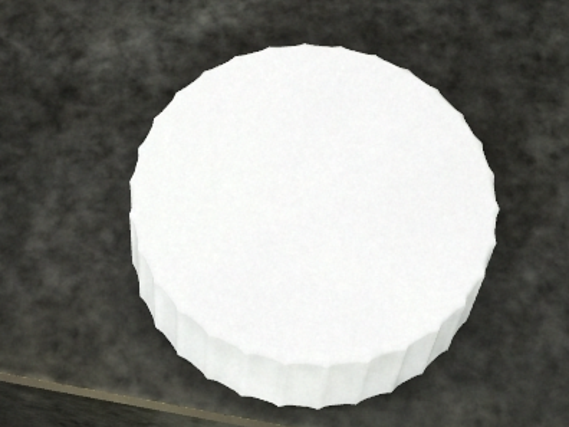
In reality, the white bottle cap is 1.9 in wide.
The range from the camera to the white bottle cap is 6.1 in.
